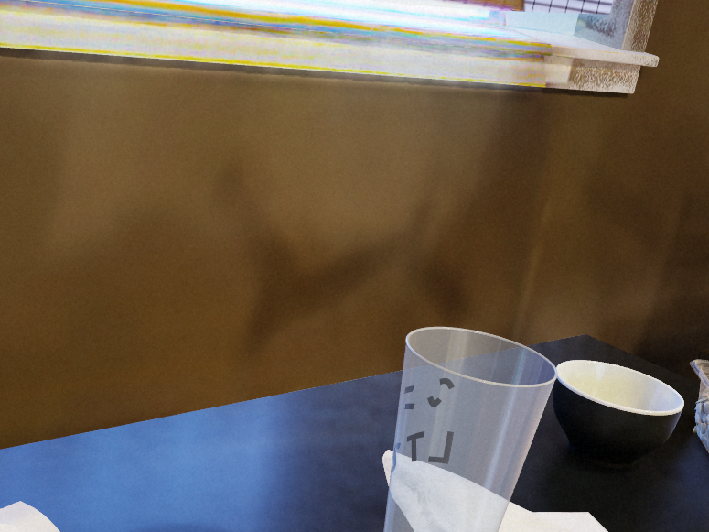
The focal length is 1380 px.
Prompt: Which one is closer to the lens, the surface at 250,380 or the small bowl at 598,404, in this image?
Response: small bowl at 598,404

Prompt: Check if the surface at 460,99 is closer to camera than the tall cup at 445,440.
Response: no

Prompt: Please tell me whether the surface at 522,325 or the surface at 158,236 is farther from the camera.
Response: surface at 522,325

